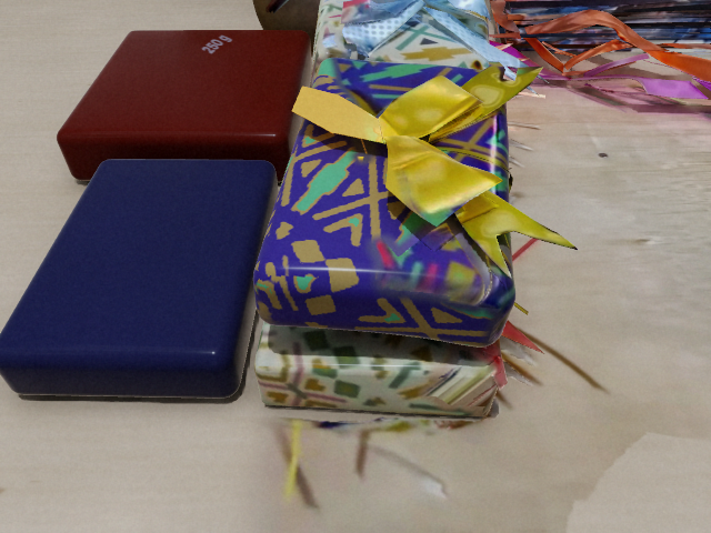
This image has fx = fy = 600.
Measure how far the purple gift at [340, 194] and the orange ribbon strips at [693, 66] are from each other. About 35.5 cm.
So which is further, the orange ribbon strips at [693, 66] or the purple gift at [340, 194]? The orange ribbon strips.
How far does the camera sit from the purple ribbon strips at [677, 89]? About 42.6 cm.
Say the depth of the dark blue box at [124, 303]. About 26.5 cm.
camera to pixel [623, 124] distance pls About 42.7 cm.
